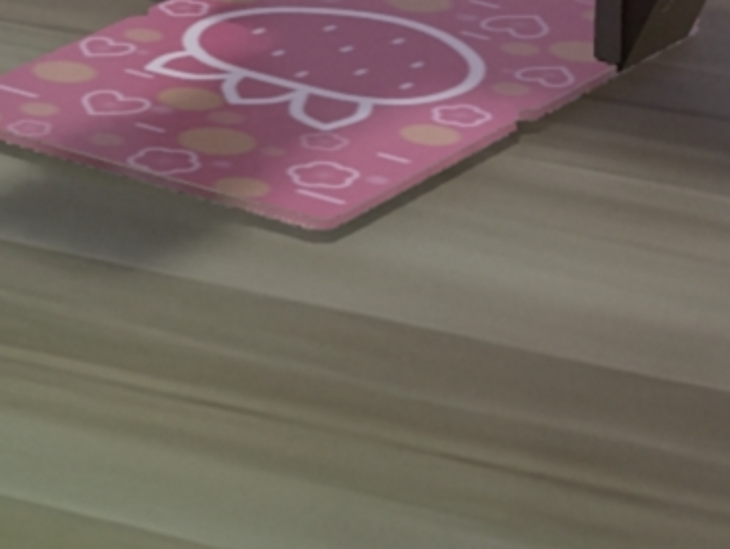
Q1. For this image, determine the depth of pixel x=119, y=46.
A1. About 905 mm.

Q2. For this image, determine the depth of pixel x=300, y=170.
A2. About 844 mm.

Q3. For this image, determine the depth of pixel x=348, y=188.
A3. About 835 mm.

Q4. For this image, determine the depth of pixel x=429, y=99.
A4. About 878 mm.

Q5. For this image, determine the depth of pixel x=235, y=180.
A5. About 839 mm.

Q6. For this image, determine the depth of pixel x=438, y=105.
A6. About 875 mm.

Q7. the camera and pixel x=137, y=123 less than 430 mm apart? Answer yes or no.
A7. No.

